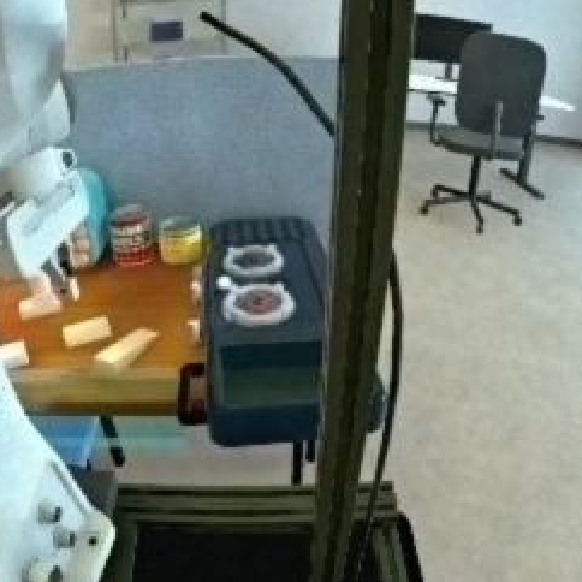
Q: Work out how far the dark toy stove located at x=244, y=385 is from the camera's viewpoint. A rough figure will do.
A: 0.52 m.
Q: Work out how far the tomato sauce can located at x=121, y=222 is from the camera's viewpoint. A rough figure will do.
A: 0.74 m.
Q: Work out how far the yellow pineapple can located at x=181, y=234 is from the camera's viewpoint. A rough figure will do.
A: 0.75 m.
Q: Work out how far the spot at pixel x=239, y=301 is from the camera's viewpoint. A rough figure will do.
A: 0.60 m.
Q: Work out how far the spot at pixel x=369, y=193 is from the camera's viewpoint. A rough figure will do.
A: 0.17 m.
Q: Work out how far the spot at pixel x=15, y=8 is from the camera's viewpoint. A rough figure will do.
A: 0.15 m.
Q: Which is more close to camera, the spot at pixel x=359, y=513 or the spot at pixel x=400, y=147?
A: The spot at pixel x=400, y=147.
Q: Quick one: depth of the spot at pixel x=34, y=460? A rough figure will do.
A: 0.28 m.
